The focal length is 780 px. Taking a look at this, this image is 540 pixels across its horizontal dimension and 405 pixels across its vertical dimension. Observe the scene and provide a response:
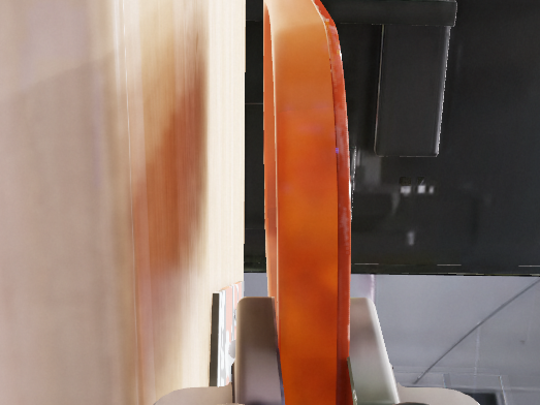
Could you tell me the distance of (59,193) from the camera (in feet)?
0.502

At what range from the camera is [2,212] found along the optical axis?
0.155 m

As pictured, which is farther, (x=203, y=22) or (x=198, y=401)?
(x=203, y=22)

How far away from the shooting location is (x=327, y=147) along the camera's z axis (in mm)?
116

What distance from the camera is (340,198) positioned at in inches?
4.50

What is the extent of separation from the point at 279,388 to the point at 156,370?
92mm

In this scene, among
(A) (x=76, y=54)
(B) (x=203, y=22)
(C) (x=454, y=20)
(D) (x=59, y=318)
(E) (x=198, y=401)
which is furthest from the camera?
(C) (x=454, y=20)

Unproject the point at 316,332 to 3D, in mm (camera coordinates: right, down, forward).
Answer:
(7, 20, 119)

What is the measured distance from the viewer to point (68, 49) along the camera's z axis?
14.2cm

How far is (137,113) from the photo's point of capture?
161mm

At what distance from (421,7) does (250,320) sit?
4.706 ft

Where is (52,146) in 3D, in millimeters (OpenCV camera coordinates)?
(-42, -11, 149)

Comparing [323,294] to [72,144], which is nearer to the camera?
[323,294]

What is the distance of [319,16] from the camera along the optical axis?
143mm

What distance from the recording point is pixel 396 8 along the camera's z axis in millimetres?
1479

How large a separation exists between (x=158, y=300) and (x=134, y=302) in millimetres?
32

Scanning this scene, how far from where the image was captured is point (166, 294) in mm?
213

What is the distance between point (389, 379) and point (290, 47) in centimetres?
5.5

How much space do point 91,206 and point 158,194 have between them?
0.133ft

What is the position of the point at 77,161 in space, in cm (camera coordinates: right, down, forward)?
(-3.7, -0.8, 15.0)

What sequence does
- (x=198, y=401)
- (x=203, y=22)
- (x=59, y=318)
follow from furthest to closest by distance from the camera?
(x=203, y=22) → (x=59, y=318) → (x=198, y=401)

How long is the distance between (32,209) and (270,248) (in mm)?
176

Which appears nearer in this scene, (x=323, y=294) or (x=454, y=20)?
(x=323, y=294)
